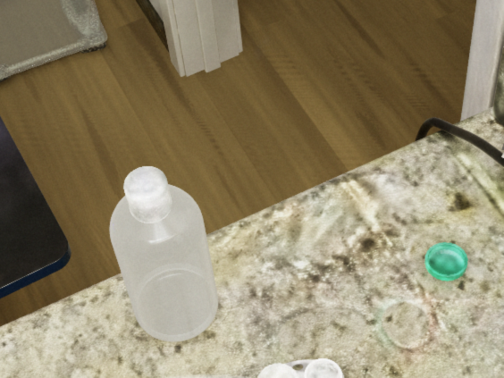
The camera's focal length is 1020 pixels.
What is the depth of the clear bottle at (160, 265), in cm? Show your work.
Actual span: about 6.4 cm
Endpoints: (122, 275), (209, 254)
Apparent span = sqrt((209 - 122)^2 + (275 - 254)^2) = 89 px
Distance from the camera = focal length * actual span / apparent span = 1020 * 6.4 / 89 = 73.3 cm
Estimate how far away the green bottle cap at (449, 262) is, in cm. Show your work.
Actual span: about 3.1 cm
Endpoints: (425, 258), (467, 265)
Apparent span = sqrt((467 - 425)^2 + (265 - 258)^2) = 43 px
Distance from the camera = focal length * actual span / apparent span = 1020 * 3.1 / 43 = 73.5 cm
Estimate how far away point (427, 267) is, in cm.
78.2
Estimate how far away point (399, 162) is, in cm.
85.7
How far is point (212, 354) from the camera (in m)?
0.772
